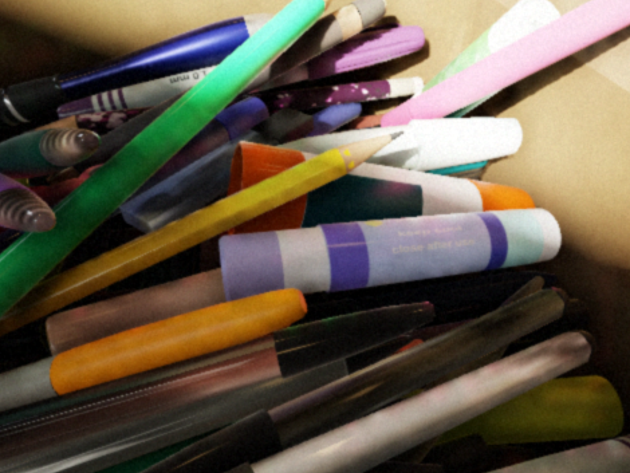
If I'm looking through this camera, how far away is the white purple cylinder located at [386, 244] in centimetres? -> 11.1 cm
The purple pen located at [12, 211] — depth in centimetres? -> 8.8 cm
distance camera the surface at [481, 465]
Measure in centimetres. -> 10.0 cm
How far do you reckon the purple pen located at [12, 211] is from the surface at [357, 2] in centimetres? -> 12.5 cm
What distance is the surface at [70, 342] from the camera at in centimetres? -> 10.4 cm
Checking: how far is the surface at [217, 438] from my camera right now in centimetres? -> 7.4 cm
